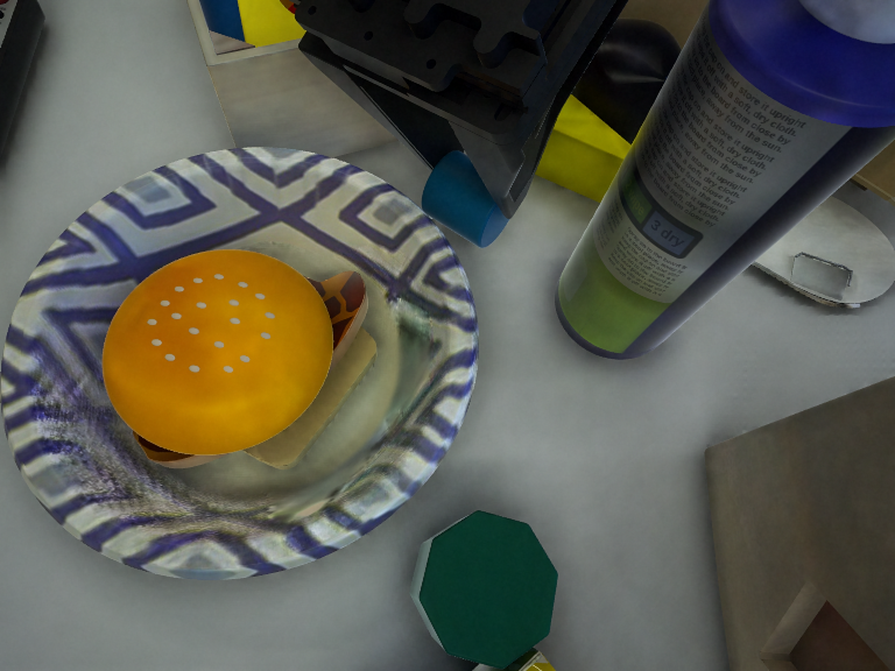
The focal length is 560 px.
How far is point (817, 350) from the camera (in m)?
0.241
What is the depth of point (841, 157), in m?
0.117
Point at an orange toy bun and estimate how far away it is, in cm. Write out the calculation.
Position in the image: (199, 350)
Opposite edges: (102, 352), (333, 352)
Span in the image = 333 − 102 = 231 px
Actual span ≈ 7.1 cm
Depth = focal length × actual span / span in the image = 560 × 7.1 / 231 = 17.2 cm
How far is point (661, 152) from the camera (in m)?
0.142
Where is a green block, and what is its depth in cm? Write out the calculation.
Position in the image: (469, 609)
Opposite edges: (426, 626), (547, 554)
Span in the image = √((547 − 426)² + (626 − 554)²) = 141 px
Actual span ≈ 3.9 cm
Depth = focal length × actual span / span in the image = 560 × 3.9 / 141 = 15.5 cm
